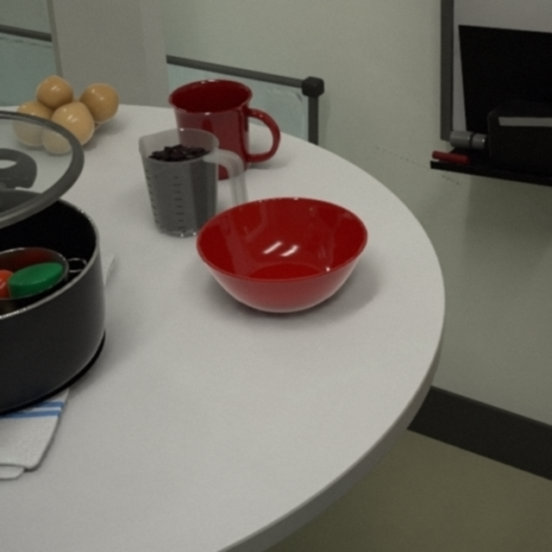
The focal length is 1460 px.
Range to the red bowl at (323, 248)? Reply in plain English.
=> 4.7 ft from the camera.
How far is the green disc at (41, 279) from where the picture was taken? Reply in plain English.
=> It's 4.1 ft away.
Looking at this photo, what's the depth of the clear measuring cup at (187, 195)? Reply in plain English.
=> Around 4.8 ft.
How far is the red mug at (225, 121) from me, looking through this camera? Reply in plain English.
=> It's about 5.1 ft away.
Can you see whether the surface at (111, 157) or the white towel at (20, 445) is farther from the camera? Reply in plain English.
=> That would be the surface at (111, 157).
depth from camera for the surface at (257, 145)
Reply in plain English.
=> Somewhere near 5.5 ft.
